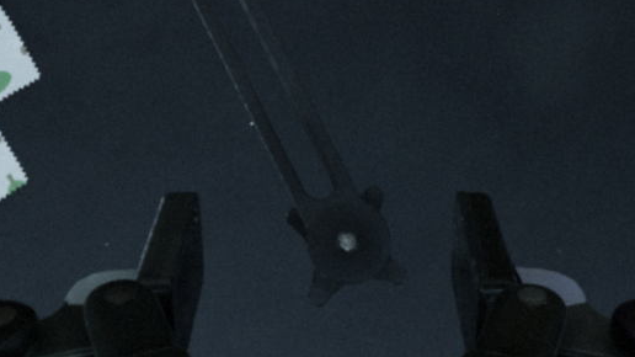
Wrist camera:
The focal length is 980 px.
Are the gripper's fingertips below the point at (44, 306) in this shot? no
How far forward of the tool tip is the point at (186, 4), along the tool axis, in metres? ~0.329 m
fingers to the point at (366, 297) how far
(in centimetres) ~30.7 cm
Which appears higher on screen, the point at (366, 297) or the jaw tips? the jaw tips
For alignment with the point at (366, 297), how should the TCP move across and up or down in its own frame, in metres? right by 0.019 m, down by 0.181 m
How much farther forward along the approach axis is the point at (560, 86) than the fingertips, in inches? ~12.1 in
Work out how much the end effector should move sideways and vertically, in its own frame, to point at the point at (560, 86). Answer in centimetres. right by 12.4 cm, down by 8.6 cm
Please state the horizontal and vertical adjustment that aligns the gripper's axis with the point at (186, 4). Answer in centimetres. left by 7.7 cm, down by 4.7 cm
